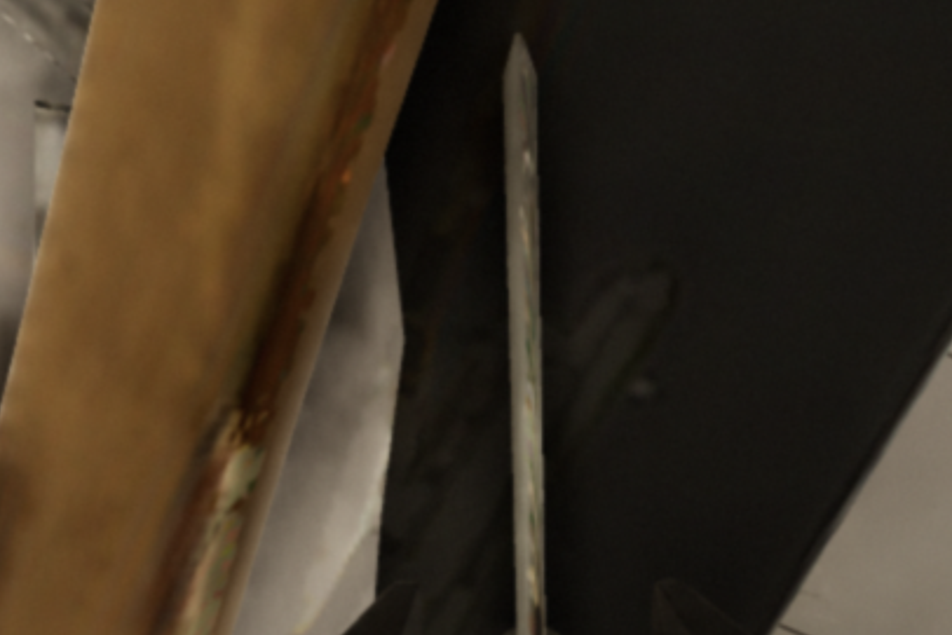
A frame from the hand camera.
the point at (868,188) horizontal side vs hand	Right
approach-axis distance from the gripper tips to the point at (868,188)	0.025 m
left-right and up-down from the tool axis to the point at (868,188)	Right: 0.044 m, up: 0.045 m
